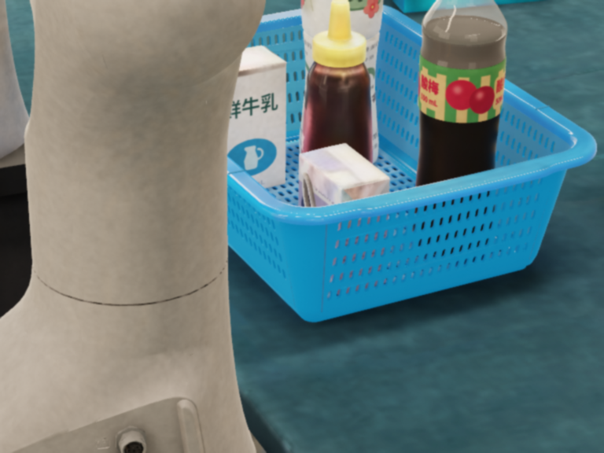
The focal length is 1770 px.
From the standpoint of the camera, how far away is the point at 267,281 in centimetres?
128.1

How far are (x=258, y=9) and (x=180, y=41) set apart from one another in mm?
45

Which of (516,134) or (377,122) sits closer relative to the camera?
(516,134)

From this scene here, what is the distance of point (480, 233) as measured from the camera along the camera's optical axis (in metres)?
1.262

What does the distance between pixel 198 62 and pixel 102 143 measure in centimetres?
9.5

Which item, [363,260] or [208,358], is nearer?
[208,358]

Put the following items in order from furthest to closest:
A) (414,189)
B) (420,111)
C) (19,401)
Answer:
1. (420,111)
2. (414,189)
3. (19,401)

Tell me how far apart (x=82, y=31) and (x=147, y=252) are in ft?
0.541

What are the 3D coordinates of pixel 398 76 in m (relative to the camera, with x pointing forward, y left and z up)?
(1.477, -0.080, 0.125)

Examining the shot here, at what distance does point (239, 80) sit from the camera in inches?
53.86

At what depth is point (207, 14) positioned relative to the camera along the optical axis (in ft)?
2.661

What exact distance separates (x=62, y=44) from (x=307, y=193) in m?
0.451

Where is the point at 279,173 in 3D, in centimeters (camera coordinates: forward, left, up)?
(142.3, 1.8, 4.3)

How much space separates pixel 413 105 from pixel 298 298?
287 mm

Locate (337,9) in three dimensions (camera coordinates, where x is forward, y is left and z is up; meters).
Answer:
(1.301, -0.026, 0.159)

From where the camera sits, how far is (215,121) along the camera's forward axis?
92.0cm

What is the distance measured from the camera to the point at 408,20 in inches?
58.21

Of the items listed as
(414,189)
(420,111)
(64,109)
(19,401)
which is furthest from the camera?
(420,111)

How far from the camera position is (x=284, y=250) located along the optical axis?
121.3 centimetres

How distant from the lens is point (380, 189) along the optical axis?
124.7 cm

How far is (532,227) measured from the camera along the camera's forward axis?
1287mm

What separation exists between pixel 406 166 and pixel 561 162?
24.0cm
